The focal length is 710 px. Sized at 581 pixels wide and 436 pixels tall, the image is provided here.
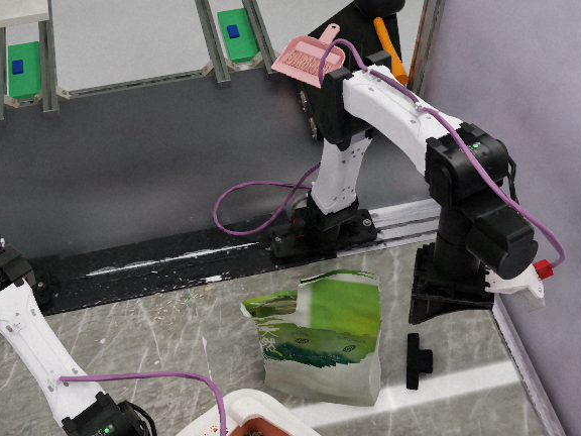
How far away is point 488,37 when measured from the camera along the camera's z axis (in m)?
1.188

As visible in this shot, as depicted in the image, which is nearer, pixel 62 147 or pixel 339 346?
pixel 339 346

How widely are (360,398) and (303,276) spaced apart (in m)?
0.262

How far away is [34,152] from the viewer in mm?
1487

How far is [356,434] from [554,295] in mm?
383

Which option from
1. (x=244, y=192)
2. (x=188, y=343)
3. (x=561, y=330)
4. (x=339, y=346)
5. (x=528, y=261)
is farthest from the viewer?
(x=244, y=192)

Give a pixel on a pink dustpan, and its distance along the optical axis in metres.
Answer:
(333, 27), 1.582 metres

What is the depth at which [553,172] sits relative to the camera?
1.063 m

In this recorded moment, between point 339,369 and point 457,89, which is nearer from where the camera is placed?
point 339,369

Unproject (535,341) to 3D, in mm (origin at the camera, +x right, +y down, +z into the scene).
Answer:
(422, 214, 1254)

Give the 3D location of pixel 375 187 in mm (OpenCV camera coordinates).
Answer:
(171, -62, 1445)

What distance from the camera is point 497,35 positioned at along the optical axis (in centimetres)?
115.4

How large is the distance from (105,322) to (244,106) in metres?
0.578

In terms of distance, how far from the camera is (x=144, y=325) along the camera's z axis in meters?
1.263

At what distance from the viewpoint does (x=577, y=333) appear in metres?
1.093

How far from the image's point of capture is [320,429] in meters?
1.160

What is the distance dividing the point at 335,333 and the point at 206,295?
1.092 ft

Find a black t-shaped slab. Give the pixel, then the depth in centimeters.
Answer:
(425,358), 121.6 centimeters

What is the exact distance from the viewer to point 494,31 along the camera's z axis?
1.162 m
